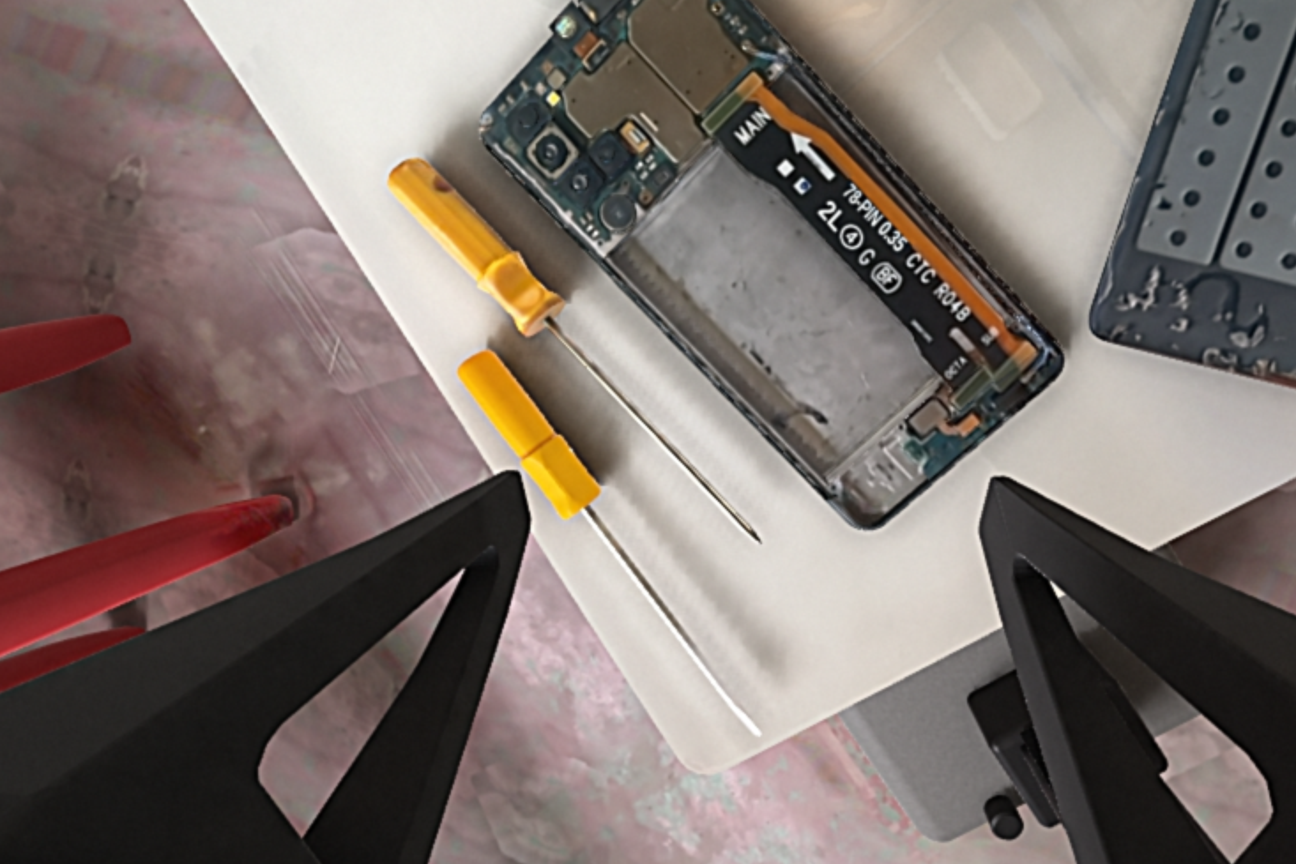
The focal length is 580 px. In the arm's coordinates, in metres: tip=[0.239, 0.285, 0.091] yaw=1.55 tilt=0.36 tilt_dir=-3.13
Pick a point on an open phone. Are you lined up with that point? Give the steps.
Open phone: pixel (766, 191)
Where the gripper would land: (754, 432)
Offset right in the picture ~ 0.003 m
Offset up in the picture ~ 0.066 m
Picture right, in the arm's axes = (cos(yaw), sin(yaw)) = (cos(1.55), sin(1.55)) = (0.021, 1.000)
Picture up, in the arm's axes = (-sin(yaw), cos(yaw)) = (-1.000, 0.021)
Move = offset right * picture right + offset up * picture up = 0.003 * (0.021, 1.000) + 0.066 * (-1.000, 0.021) = (-0.066, 0.004) m
Target = tip + move = (0.239, 0.285) + (-0.066, 0.004) = (0.173, 0.289) m
Length of the move = sqrt((-0.066)**2 + 0.004**2) = 0.066 m
Lined up (within 0.02 m)? 0.066 >= 0.02, so no
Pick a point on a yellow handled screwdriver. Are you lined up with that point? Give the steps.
Yellow handled screwdriver: pixel (529, 295)
Where the gripper would land: (754, 432)
Offset right in the picture ~ -0.058 m
Offset up in the picture ~ 0.039 m
Picture right, in the arm's axes = (cos(yaw), sin(yaw)) = (cos(1.55), sin(1.55)) = (0.021, 1.000)
Picture up, in the arm's axes = (-sin(yaw), cos(yaw)) = (-1.000, 0.021)
Move = offset right * picture right + offset up * picture up = -0.058 * (0.021, 1.000) + 0.039 * (-1.000, 0.021) = (-0.040, -0.057) m
Target = tip + move = (0.239, 0.285) + (-0.040, -0.057) = (0.199, 0.228) m
Length of the move = sqrt((-0.040)**2 + (-0.057)**2) = 0.070 m
Lined up (within 0.02 m)? 0.070 >= 0.02, so no
